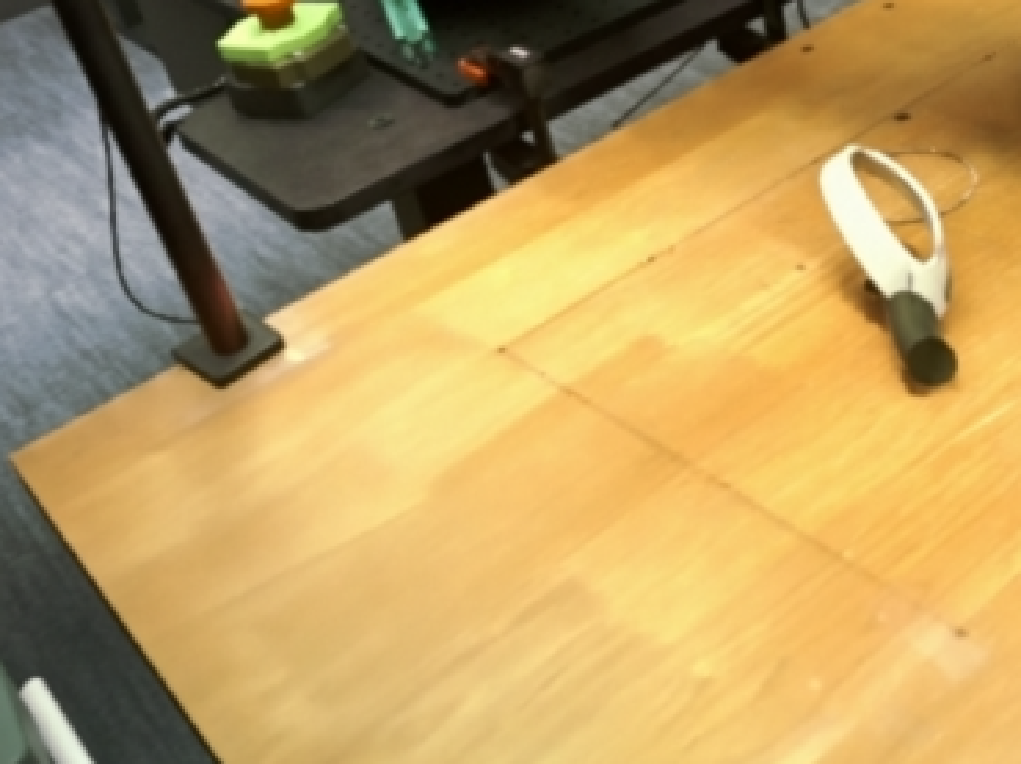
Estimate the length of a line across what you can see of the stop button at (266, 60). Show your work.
Real size: about 10.4 cm
Edges: (224, 85), (342, 18)
Size in pixels = sqrt((342 - 224)^2 + (85 - 18)^2) = 136 px
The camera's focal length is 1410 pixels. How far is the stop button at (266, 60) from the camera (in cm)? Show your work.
Depth = focal length * real size / size in pixels = 1410 * 10.4 / 136 = 107.8 cm
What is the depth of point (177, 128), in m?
1.096
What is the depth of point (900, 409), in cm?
64.2
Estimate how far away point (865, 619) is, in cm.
54.2
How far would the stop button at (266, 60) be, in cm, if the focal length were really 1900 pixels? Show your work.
Depth = focal length * real size / size in pixels = 1900 * 10.4 / 136 = 145.3 cm
